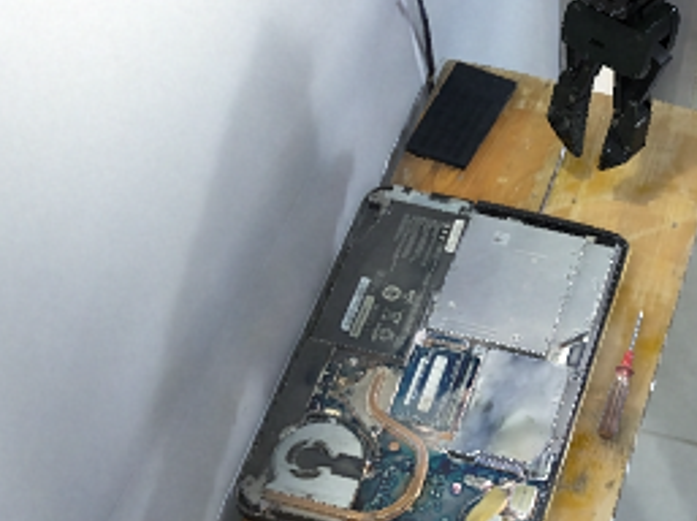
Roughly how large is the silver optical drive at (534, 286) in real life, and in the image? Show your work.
Physical size ≈ 12.8 cm
Opposite edges: (454, 260), (596, 307)
Apparent size = √((596 − 454)² + (307 − 260)²) = 150 px
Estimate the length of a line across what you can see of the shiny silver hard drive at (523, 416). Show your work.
Physical size ≈ 7.3 cm
Opposite edges: (469, 398), (555, 427)
Apparent size = √((555 − 469)² + (427 − 398)²) = 91 px
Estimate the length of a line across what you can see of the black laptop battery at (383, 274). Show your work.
Physical size ≈ 8.6 cm
Opposite edges: (344, 258), (437, 298)
Apparent size = √((437 − 344)² + (298 − 258)²) = 101 px
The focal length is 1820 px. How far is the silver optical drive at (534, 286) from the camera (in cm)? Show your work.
Distance from the camera = focal length × physical size / apparent size = 1820 × 12.8 / 150 = 155.3 cm
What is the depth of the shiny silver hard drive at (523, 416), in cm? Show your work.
Distance from the camera = focal length × physical size / apparent size = 1820 × 7.3 / 91 = 146.0 cm
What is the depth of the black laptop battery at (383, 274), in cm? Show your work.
Distance from the camera = focal length × physical size / apparent size = 1820 × 8.6 / 101 = 155.0 cm
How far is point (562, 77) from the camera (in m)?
1.530
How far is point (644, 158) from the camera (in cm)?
164.5
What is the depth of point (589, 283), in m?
1.529
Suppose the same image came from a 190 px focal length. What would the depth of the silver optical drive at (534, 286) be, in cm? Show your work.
Distance from the camera = focal length × physical size / apparent size = 190 × 12.8 / 150 = 16.2 cm
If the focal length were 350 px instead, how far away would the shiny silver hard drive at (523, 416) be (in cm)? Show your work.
Distance from the camera = focal length × physical size / apparent size = 350 × 7.3 / 91 = 28.1 cm
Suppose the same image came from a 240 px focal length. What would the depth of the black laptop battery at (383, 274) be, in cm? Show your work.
Distance from the camera = focal length × physical size / apparent size = 240 × 8.6 / 101 = 20.4 cm
